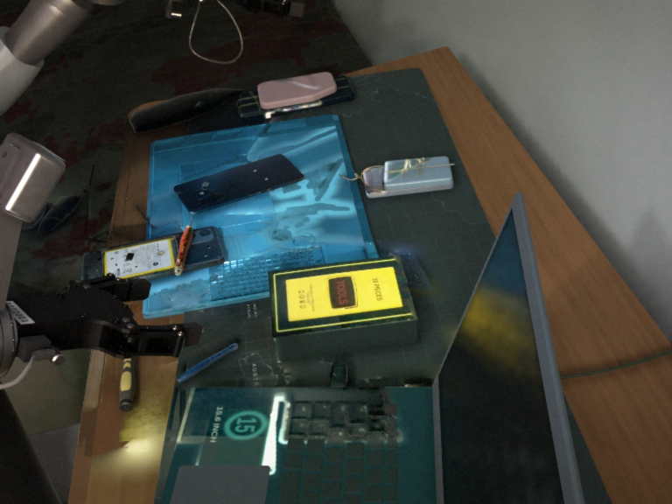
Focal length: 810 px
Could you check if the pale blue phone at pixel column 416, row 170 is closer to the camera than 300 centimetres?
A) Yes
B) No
A

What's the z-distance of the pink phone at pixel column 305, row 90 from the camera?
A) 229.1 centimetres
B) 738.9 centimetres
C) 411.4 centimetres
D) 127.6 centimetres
D

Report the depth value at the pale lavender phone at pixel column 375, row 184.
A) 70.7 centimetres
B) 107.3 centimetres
B

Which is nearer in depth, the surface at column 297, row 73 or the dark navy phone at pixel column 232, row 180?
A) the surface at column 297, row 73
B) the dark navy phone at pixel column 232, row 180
B

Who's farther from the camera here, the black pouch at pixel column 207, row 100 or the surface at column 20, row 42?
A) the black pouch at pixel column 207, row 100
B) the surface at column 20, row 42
A

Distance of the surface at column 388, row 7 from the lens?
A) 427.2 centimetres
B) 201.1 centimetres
B

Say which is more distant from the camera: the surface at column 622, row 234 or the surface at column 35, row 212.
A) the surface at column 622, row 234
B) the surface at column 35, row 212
A

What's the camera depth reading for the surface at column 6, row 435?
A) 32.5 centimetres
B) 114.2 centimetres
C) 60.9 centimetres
B

